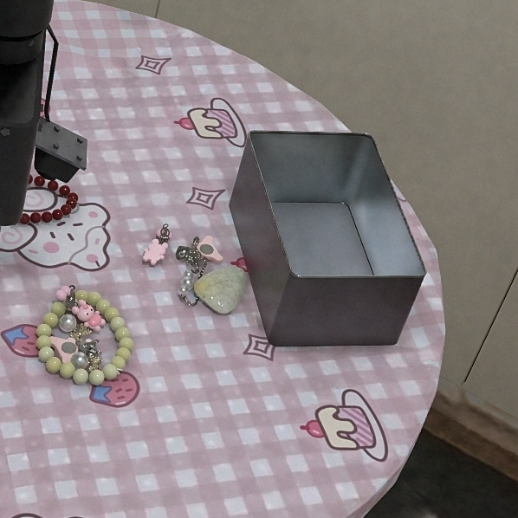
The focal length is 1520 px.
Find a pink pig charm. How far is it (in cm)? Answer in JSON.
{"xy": [67, 294], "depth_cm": 100.1}
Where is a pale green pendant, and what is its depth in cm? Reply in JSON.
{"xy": [222, 301], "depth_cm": 103.6}
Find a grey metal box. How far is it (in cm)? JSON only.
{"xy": [315, 253], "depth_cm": 110.2}
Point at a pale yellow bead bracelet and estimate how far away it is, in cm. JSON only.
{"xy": [100, 303], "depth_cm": 101.1}
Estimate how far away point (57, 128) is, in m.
0.90
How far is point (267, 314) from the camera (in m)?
1.03
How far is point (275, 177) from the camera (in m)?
1.12
